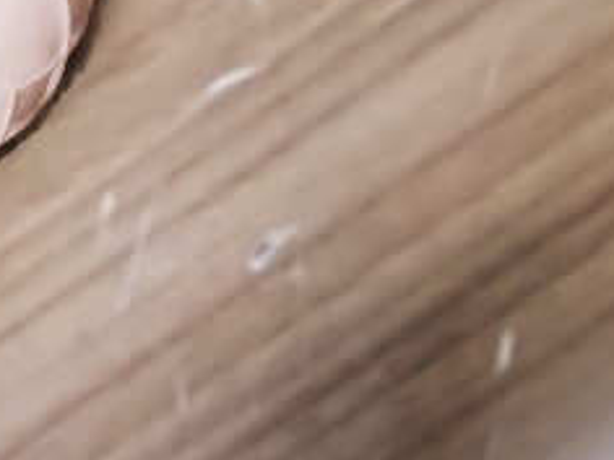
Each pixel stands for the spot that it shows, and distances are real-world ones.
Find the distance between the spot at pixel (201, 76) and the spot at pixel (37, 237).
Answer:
3.2 cm
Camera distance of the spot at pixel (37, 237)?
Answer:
17.4 cm
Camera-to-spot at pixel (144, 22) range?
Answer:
17.5 cm
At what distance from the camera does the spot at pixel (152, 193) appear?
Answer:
17.3 cm
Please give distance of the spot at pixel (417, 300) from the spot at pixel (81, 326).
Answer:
4.7 cm
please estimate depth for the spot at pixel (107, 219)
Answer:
17.3 cm
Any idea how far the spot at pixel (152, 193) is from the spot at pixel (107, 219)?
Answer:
0.7 cm
